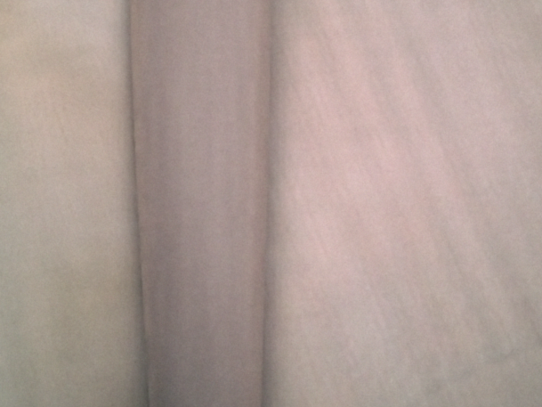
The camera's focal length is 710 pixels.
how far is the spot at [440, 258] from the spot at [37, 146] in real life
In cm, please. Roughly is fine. 7 cm
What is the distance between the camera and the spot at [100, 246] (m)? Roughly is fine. 0.12 m
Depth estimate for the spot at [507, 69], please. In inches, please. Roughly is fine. 5 in
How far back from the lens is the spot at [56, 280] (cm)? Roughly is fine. 11 cm
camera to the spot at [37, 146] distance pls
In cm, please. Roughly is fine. 12 cm
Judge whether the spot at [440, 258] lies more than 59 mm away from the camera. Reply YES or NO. YES
